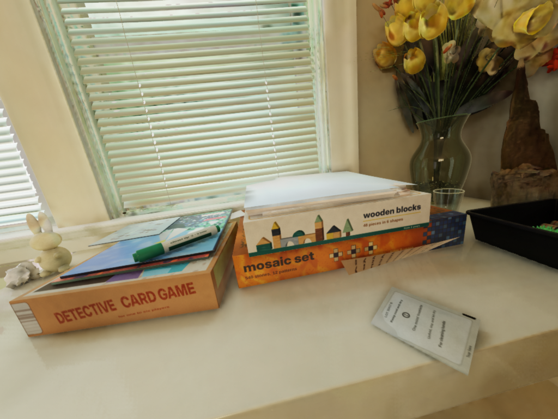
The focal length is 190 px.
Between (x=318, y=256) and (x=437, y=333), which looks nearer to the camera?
(x=437, y=333)

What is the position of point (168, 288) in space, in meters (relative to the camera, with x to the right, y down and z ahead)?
(-0.134, 0.096, 0.229)

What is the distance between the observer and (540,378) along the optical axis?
180mm

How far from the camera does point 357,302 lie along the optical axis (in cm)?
22.4

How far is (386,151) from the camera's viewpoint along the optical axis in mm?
586

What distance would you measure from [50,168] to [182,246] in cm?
47.3

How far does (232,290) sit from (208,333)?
2.75 inches

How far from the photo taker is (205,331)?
0.211m

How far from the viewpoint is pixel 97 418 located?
0.145 meters

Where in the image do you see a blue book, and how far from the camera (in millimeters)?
(106, 259), 283 millimeters

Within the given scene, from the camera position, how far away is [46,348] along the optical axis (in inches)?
8.46

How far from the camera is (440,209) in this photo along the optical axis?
33.6 cm

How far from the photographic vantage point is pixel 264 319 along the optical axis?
0.708ft

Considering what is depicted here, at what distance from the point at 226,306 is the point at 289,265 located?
100 mm

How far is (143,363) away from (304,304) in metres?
0.173

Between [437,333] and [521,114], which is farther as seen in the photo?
[521,114]

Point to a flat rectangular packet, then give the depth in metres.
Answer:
[397,317], 0.189 metres

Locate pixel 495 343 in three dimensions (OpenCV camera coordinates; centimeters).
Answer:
(18.5, 11.4, 16.2)

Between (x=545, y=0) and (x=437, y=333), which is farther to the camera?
(x=545, y=0)
